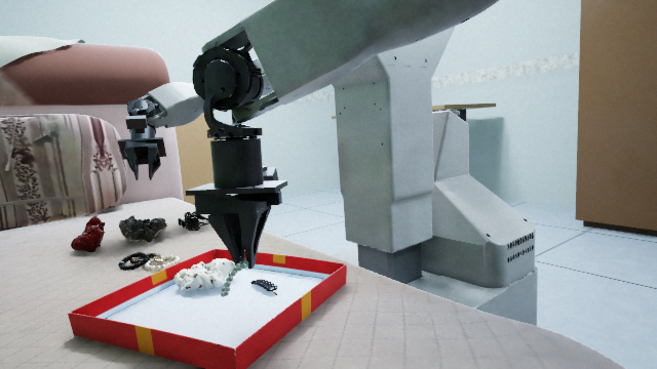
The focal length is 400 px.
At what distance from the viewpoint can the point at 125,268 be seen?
76.5 centimetres

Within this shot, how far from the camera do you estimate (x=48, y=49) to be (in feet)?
4.535

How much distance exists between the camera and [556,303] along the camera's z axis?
132.7cm

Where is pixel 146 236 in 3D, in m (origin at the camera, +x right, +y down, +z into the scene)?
(-0.444, 0.126, 0.963)

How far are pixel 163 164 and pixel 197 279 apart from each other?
114.1 centimetres

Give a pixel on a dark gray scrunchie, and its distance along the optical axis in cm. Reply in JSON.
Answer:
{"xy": [131, 227], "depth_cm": 96.3}

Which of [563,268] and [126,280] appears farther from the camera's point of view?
[563,268]

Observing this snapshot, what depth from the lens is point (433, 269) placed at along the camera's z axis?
40.28 inches

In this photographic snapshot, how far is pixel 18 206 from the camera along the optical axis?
1.198 m

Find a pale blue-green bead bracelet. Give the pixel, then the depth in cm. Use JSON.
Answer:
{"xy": [239, 269], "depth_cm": 45.1}

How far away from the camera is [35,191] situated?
1226 mm

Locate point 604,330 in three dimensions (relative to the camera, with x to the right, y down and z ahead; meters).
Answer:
(0.801, 0.425, 1.149)

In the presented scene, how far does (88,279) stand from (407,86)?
0.744m

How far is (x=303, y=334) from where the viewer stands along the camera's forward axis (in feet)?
1.528

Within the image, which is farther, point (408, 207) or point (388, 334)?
point (408, 207)

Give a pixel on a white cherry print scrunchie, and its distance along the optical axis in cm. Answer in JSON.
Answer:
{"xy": [187, 277], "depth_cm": 60.7}

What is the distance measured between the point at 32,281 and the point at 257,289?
454mm

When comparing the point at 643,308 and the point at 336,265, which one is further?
the point at 643,308

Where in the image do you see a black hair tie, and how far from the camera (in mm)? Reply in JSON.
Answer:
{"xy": [120, 264], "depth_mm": 779}

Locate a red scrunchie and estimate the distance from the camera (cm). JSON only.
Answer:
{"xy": [93, 241], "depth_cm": 89.9}

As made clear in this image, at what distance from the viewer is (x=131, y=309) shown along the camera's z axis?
0.563 meters

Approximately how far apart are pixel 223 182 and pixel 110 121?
1.291 meters
